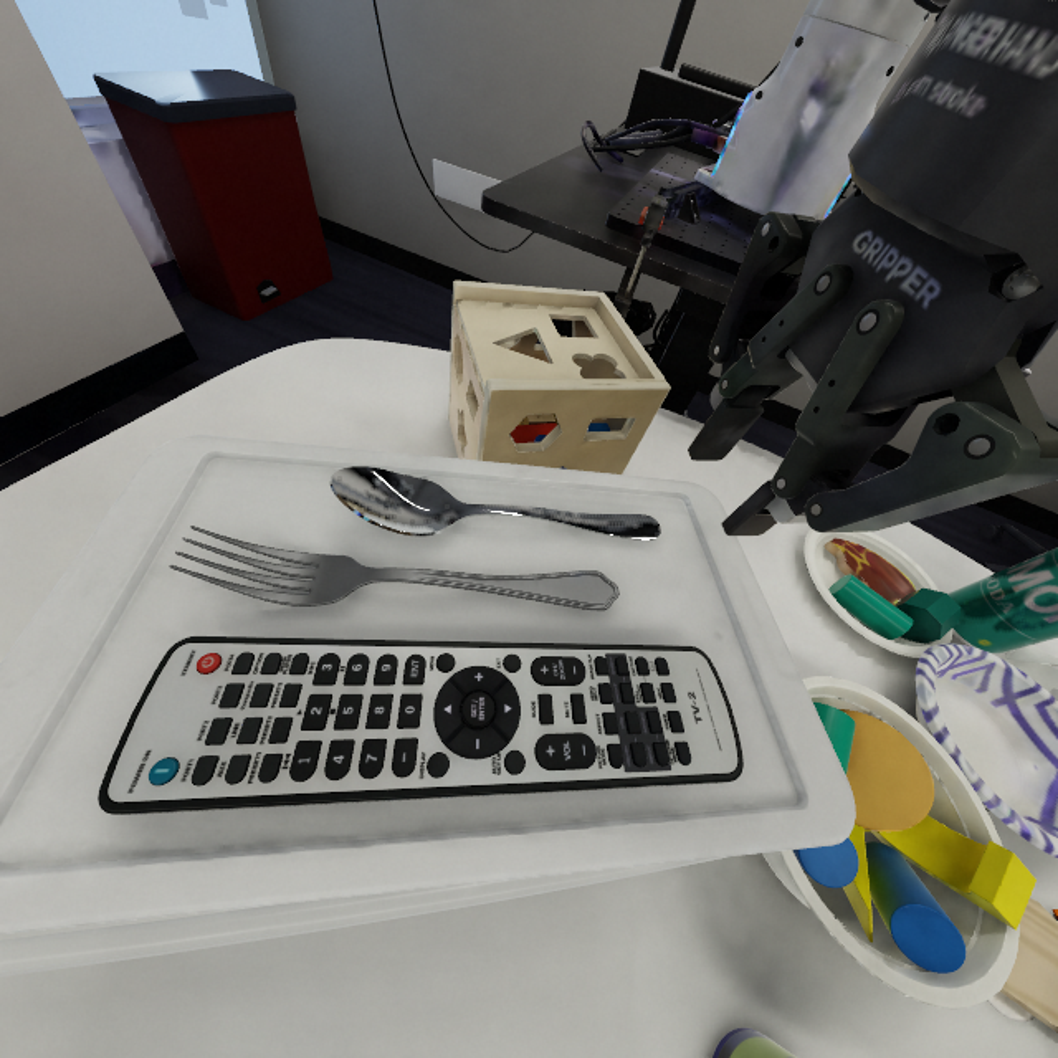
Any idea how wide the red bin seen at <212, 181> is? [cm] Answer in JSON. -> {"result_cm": 58.4}
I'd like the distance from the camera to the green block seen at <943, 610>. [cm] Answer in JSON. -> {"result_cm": 36.1}
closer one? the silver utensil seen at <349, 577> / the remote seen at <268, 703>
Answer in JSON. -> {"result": "remote"}
